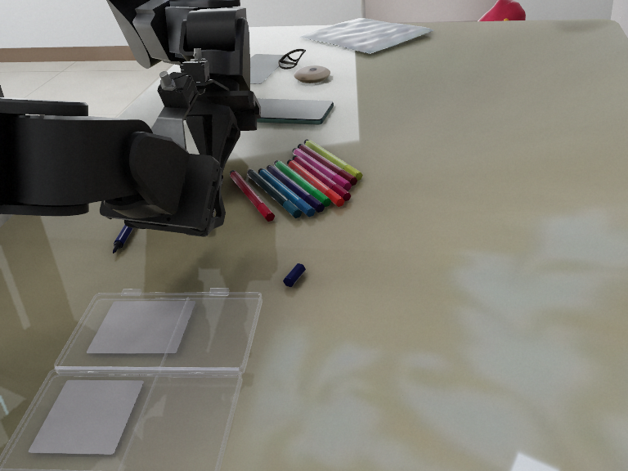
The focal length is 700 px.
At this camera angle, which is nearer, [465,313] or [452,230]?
[465,313]

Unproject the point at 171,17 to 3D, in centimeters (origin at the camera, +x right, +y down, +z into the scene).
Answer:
(-19.5, -29.7, 95.6)

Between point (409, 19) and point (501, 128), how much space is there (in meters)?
1.081

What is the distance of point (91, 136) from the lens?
0.481m

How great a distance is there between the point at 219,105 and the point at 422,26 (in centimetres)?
71.1

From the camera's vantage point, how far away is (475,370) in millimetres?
555

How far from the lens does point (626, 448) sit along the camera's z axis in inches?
18.92

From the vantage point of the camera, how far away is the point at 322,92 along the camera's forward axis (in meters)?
1.105

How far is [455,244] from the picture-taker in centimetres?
71.1

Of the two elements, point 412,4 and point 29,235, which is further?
point 412,4

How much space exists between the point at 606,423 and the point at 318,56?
2.998ft

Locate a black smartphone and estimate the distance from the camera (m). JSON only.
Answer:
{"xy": [320, 112], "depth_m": 1.014}

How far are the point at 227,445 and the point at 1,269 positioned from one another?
0.368 meters

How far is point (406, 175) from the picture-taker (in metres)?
0.846

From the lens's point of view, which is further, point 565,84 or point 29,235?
point 565,84

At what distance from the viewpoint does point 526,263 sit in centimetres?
67.3

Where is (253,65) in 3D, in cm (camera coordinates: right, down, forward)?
(-10.6, -30.2, 124.2)

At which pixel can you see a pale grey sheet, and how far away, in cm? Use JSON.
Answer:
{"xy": [352, 36], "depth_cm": 130.8}

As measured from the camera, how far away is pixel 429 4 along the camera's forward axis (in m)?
1.891
